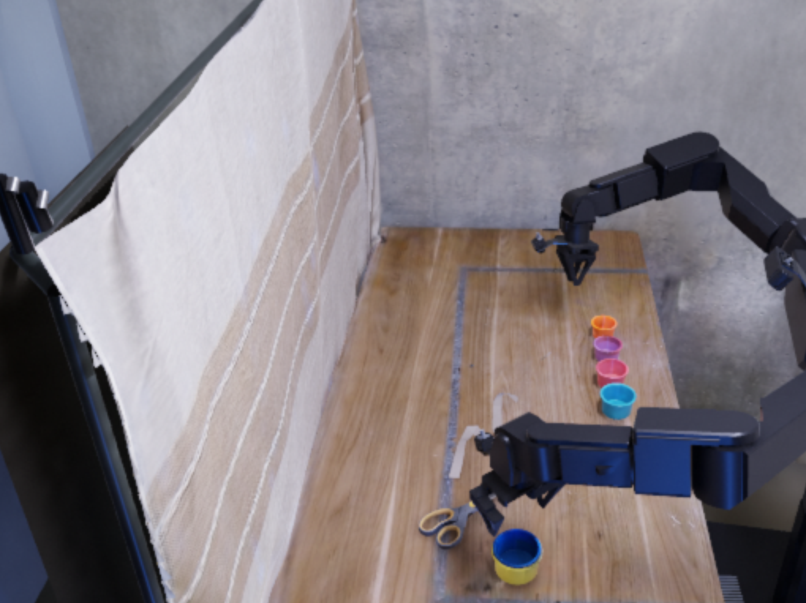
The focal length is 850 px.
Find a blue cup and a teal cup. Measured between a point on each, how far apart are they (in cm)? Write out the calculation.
Blue cup: pixel (508, 553), depth ≈ 144.0 cm
Teal cup: pixel (626, 397), depth ≈ 177.1 cm
Offset across the image ≈ 33.9 cm
Depth offset = 177.1 - 144.0 = 33.1 cm
Straight-line distance = √(offset across the image² + depth offset²) = √(33.9² + 33.1²) = 47.4 cm
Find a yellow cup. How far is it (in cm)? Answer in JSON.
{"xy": [517, 573], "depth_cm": 137.6}
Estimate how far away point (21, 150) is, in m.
2.291
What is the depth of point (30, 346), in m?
0.753
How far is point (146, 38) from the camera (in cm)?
217.7
